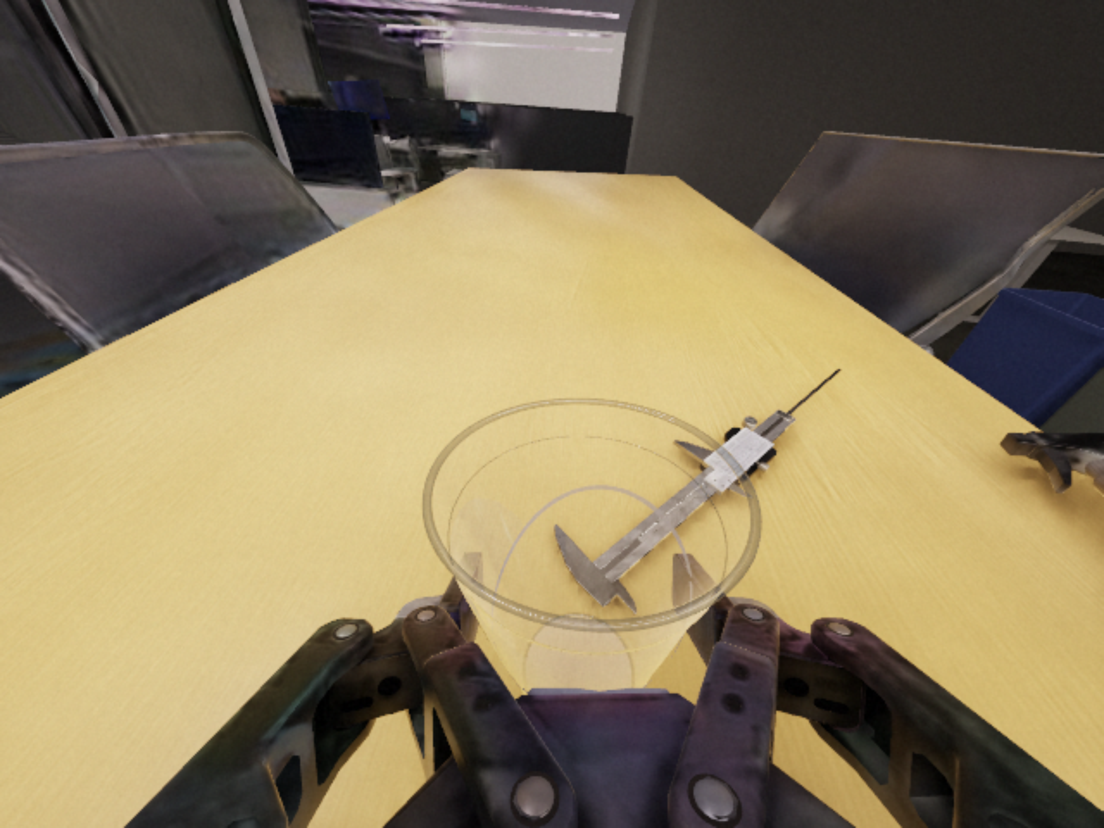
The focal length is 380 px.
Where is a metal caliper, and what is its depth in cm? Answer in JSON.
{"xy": [756, 445], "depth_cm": 29.1}
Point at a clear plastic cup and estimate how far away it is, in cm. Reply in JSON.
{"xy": [632, 504], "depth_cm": 15.4}
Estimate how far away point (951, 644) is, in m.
0.200
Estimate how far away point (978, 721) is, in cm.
6.9
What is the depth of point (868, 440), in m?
0.328
